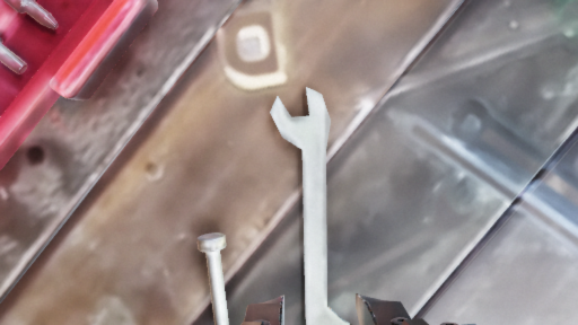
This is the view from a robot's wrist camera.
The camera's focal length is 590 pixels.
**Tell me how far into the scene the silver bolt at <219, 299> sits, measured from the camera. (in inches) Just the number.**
10.5

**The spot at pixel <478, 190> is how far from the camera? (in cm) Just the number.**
27.1

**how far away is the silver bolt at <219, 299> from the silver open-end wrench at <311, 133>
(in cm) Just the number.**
8.6

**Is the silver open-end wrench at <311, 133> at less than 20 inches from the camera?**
Yes

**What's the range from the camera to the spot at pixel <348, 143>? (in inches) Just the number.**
10.7

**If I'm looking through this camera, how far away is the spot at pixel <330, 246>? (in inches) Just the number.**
10.8

